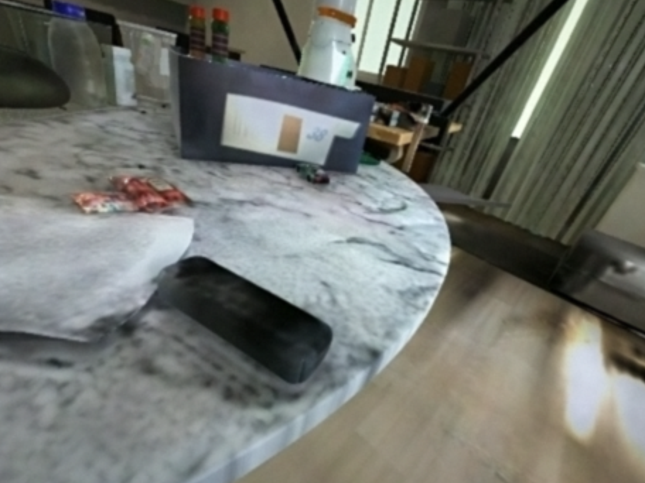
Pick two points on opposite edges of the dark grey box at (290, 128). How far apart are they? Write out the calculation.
Actual span ≈ 27.5 cm
Opposite edges: (171, 100), (363, 146)
Span in pixels = sqrt((363 - 171)^2 + (146 - 100)^2) = 197 px
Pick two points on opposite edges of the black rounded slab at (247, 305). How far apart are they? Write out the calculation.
Actual span ≈ 3.6 cm
Opposite edges: (225, 340), (261, 286)
Span in pixels = sqrt((261 - 225)^2 + (340 - 286)^2) = 65 px
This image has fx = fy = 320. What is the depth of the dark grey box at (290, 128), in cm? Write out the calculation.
Distance from the camera = focal length * actual span / span in pixels = 320 * 27.5 / 197 = 44.7 cm
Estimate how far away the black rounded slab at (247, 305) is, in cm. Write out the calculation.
Distance from the camera = focal length * actual span / span in pixels = 320 * 3.6 / 65 = 17.7 cm
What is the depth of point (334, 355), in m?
0.18
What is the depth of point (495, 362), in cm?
133.0
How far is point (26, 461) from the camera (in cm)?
10.8
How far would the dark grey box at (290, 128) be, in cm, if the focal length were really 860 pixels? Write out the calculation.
Distance from the camera = focal length * actual span / span in pixels = 860 * 27.5 / 197 = 120.1 cm
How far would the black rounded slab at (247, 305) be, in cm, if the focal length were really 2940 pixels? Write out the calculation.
Distance from the camera = focal length * actual span / span in pixels = 2940 * 3.6 / 65 = 162.8 cm
